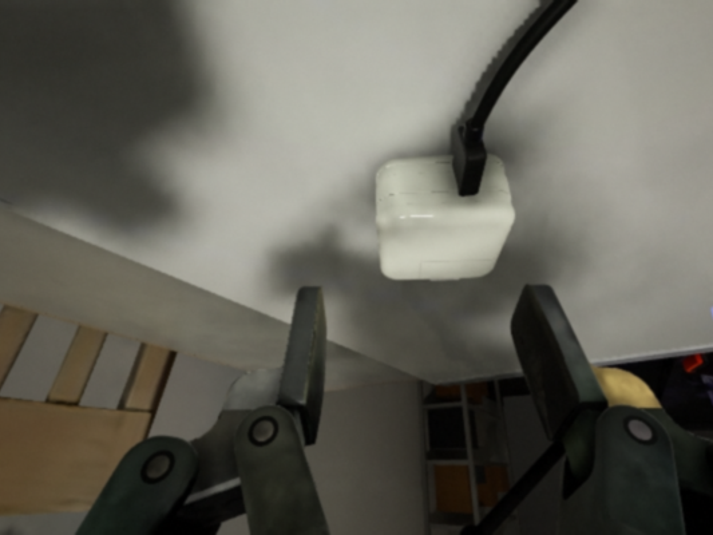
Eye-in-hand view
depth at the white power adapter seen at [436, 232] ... 118 mm.
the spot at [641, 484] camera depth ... 62 mm.
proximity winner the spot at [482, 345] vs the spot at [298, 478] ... The spot at [298, 478].
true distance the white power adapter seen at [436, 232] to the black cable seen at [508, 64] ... 50 mm.
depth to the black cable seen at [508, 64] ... 83 mm.
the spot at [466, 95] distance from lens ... 106 mm.
